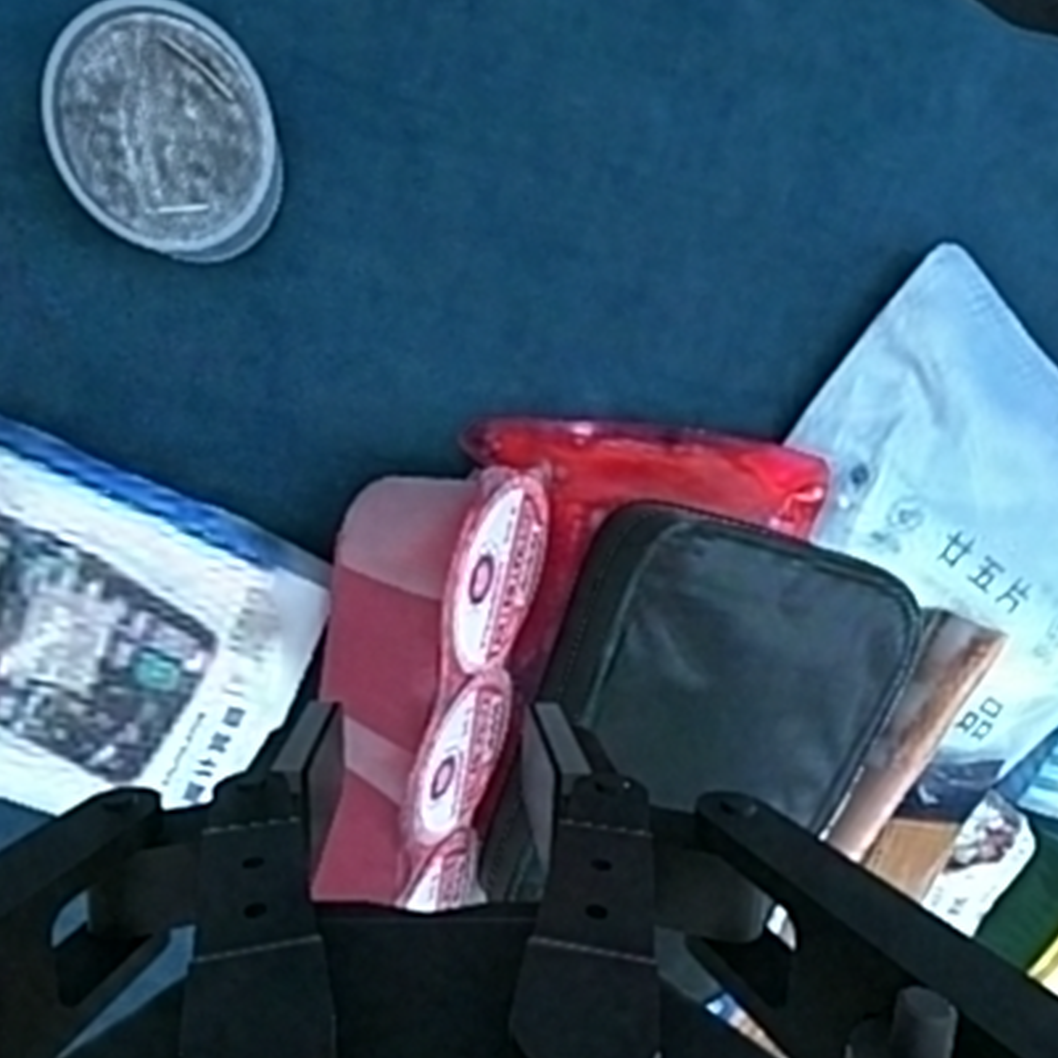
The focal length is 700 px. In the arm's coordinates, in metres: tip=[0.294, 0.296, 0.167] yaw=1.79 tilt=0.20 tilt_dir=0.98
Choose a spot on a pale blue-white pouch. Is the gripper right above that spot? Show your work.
Pale blue-white pouch: pixel (924, 404)
Going straight down, the gripper lands at: (402, 613)
Error right in the image ≈ 0.213 m
Error up in the image ≈ 0.064 m
Image right, in the arm's axes = (cos(yaw), sin(yaw)) = (cos(1.79), sin(1.79)) = (-0.217, 0.976)
Image up, in the arm's axes = (-sin(yaw), cos(yaw)) = (-0.976, -0.217)
Move = error right × image right + error up × image up = 0.213 × (-0.217, 0.976) + 0.064 × (-0.976, -0.217) = (-0.109, 0.194) m
Target = tip + move = (0.294, 0.296) + (-0.109, 0.194) = (0.185, 0.490) m
Distance to move = √((-0.109)² + 0.194²) = 0.223 m
Lined up (within 0.02 m)? 0.223 ≥ 0.02, so no
